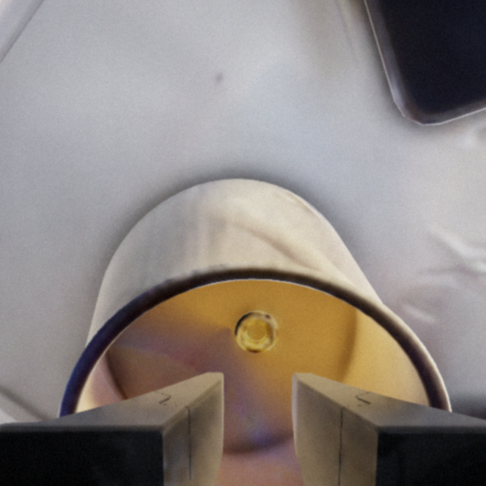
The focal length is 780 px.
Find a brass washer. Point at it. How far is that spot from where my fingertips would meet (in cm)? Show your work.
Where the fingertips would meet: pixel (257, 387), depth ≈ 18.7 cm
Brass washer: pixel (243, 323), depth ≈ 22.9 cm
Ahead = object depth − fingertip depth = 22.9 − 18.7 = 4.2 cm
Right of the fingertips ≈ -0.3 cm
Down from the fingertips ≈ -1.0 cm
Distance = √(ahead² + right² + down²) = √(4.2² + (-0.3)² + (-1.0)²) = 4.3 cm
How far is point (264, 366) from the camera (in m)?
0.234
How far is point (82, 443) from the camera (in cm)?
11.3
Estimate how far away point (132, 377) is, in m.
0.235
